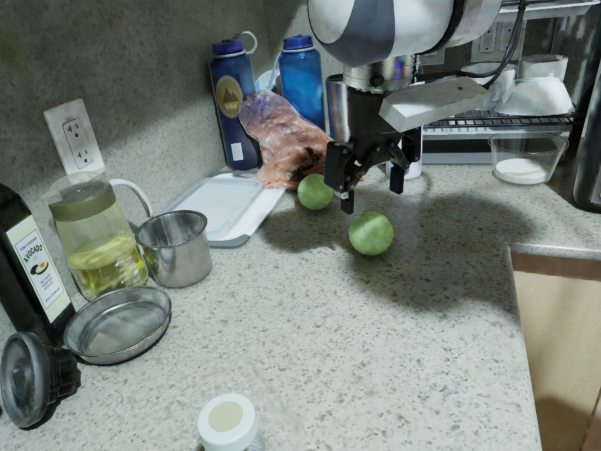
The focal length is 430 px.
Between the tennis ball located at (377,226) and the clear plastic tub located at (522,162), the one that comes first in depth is the tennis ball.
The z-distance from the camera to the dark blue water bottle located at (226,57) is 35.4 inches.
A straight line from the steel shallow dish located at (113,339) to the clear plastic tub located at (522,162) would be 28.6 inches long.
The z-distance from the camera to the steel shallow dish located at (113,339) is 21.4 inches.
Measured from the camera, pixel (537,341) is 30.1 inches away.
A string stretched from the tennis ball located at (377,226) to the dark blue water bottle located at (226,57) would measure 20.5 inches.
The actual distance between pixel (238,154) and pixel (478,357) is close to 27.3 inches.
